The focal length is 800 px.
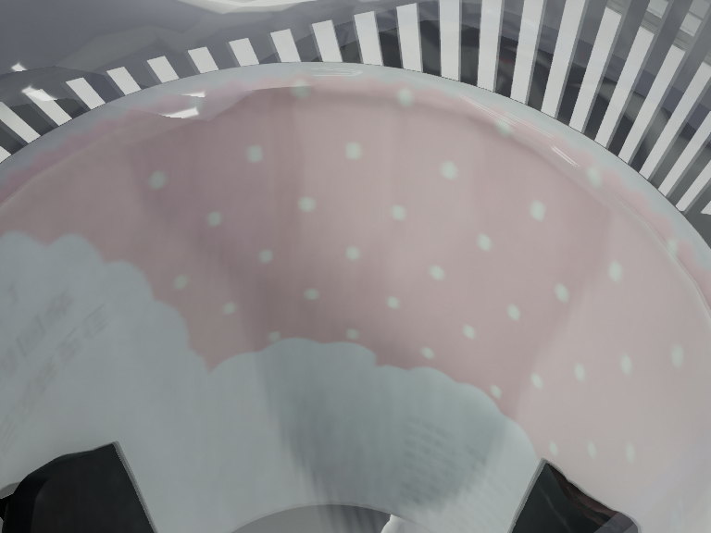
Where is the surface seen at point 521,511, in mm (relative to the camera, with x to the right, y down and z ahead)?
(23, 34, 111)

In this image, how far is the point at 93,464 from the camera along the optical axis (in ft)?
0.306

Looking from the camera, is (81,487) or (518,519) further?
(518,519)

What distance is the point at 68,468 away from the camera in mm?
86

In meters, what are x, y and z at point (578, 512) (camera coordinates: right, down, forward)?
(0.024, 0.027, 0.088)

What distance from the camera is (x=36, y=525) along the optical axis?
0.255 feet

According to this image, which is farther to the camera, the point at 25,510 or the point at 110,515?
the point at 110,515

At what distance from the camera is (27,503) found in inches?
3.04

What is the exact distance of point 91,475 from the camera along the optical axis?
0.093m

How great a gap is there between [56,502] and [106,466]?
15mm

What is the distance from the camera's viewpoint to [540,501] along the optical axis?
0.102 metres

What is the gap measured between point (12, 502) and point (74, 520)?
0.039ft

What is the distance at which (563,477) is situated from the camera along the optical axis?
0.314 ft

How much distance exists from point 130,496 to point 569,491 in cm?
5.7

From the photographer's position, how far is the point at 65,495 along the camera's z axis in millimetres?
85

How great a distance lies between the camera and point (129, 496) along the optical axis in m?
0.107

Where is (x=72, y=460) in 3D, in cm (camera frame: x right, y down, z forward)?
(-3.1, 2.1, 8.8)
